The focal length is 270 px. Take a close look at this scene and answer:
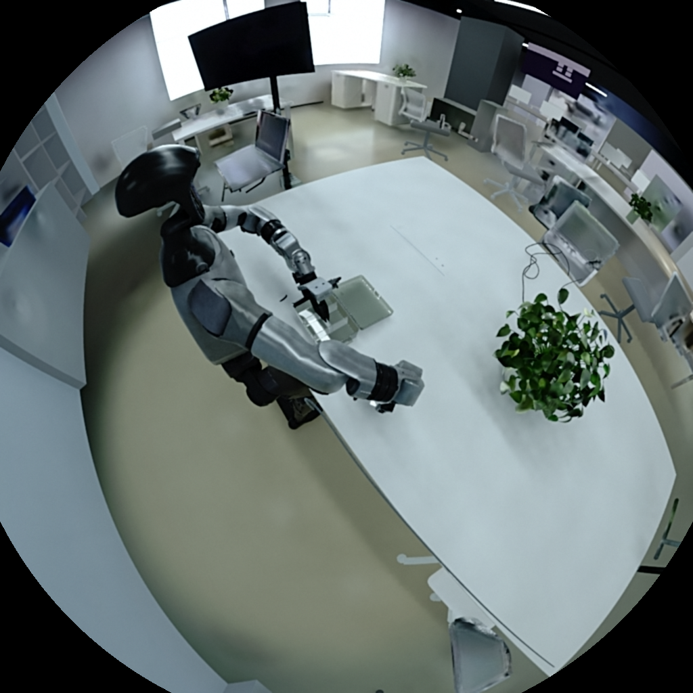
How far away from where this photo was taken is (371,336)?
0.745 meters

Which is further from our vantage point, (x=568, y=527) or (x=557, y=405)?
(x=568, y=527)

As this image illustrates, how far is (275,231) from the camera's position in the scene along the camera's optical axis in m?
0.601

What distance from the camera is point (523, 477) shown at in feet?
1.906

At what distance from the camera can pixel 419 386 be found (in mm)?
417

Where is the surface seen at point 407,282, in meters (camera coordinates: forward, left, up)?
(0.831, -0.195, 0.206)

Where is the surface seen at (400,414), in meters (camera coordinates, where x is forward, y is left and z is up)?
(0.656, -0.137, -0.173)

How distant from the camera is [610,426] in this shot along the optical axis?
633 mm

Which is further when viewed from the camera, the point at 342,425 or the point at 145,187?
the point at 342,425

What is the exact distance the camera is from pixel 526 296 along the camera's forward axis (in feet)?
2.765

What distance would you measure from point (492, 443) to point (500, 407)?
0.108 metres

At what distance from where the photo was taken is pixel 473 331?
2.513 ft

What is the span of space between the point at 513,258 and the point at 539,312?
568 mm

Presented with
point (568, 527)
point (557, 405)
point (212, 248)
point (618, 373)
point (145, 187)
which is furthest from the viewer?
point (618, 373)

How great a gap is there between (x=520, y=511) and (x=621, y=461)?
58.3 cm

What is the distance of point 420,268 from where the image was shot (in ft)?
2.822

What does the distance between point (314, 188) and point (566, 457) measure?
1.424 metres
